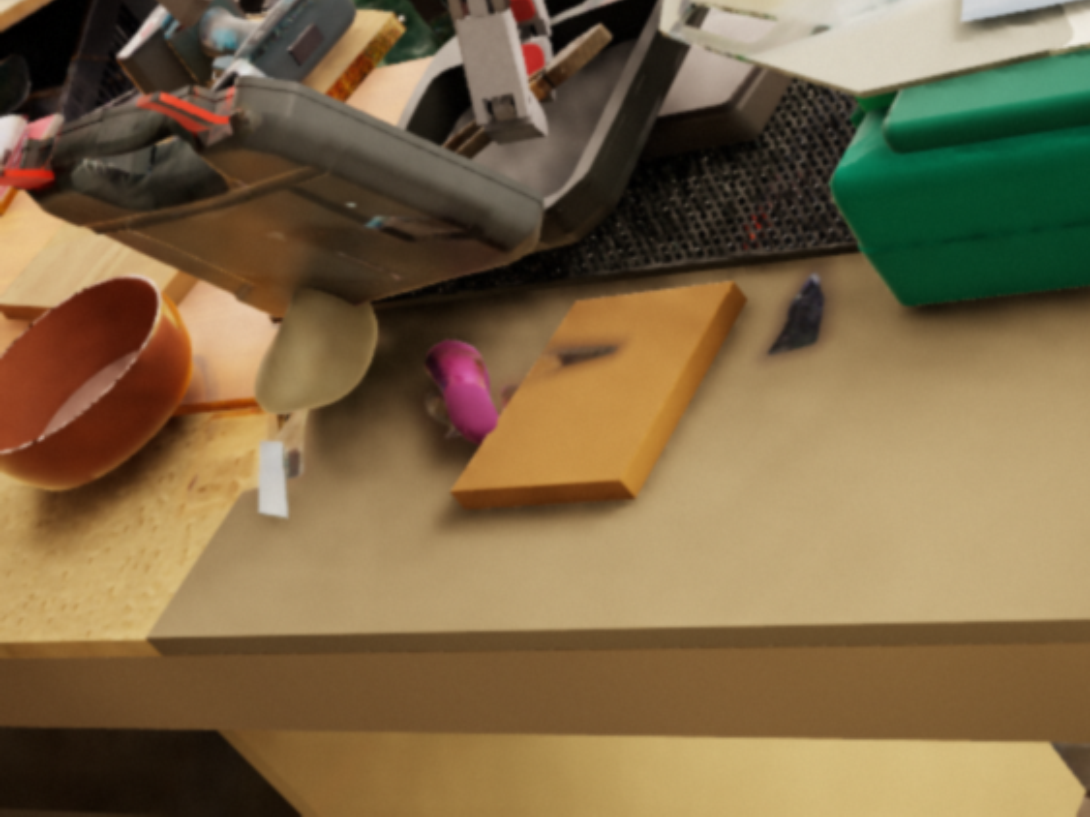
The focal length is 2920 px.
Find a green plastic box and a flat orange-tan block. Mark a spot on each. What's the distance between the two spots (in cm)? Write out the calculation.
Green plastic box: pixel (914, 186), depth ≈ 165.5 cm
Flat orange-tan block: pixel (628, 359), depth ≈ 184.1 cm
Offset across the image ≈ 18.9 cm
Depth offset = 184.1 − 165.5 = 18.6 cm
Straight-line distance = √(offset across the image² + depth offset²) = √(18.9² + 18.6²) = 26.5 cm
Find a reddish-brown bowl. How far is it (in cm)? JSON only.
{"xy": [97, 384], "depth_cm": 226.9}
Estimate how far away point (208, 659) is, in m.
1.961
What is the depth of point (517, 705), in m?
1.808
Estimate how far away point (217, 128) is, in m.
1.770
